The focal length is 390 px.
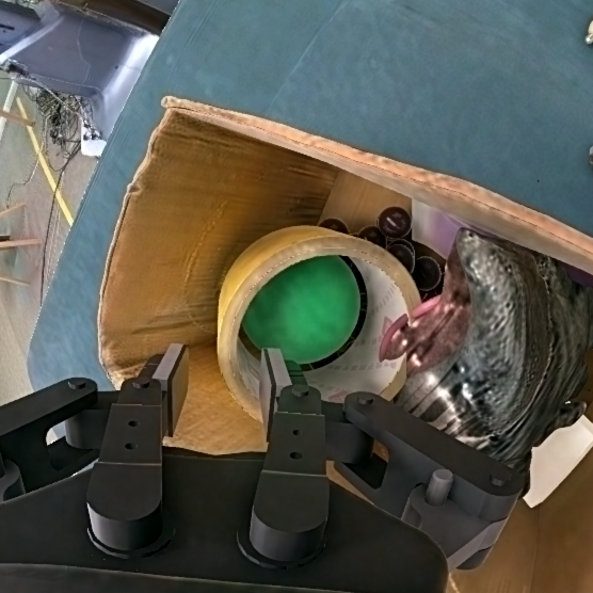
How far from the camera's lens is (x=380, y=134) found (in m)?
0.233

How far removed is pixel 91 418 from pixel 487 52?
271 mm

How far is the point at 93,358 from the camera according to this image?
1.459ft

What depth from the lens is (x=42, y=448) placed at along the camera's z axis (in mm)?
79

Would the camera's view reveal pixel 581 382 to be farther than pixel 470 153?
No

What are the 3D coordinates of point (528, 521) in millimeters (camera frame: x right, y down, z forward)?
(130, 127, 165)

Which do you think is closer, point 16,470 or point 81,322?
point 16,470

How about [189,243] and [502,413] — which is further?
[189,243]

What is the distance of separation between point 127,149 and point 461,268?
352 mm

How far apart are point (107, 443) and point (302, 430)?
1.65 inches

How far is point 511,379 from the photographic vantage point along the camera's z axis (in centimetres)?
12.2

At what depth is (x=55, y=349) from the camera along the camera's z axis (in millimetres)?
502

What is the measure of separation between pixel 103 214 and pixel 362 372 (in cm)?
34.1

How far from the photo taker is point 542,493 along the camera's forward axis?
0.545 feet

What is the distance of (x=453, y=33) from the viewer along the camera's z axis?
0.634 feet

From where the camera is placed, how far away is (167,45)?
0.997ft

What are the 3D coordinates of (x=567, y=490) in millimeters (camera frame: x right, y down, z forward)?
(148, 110, 158)
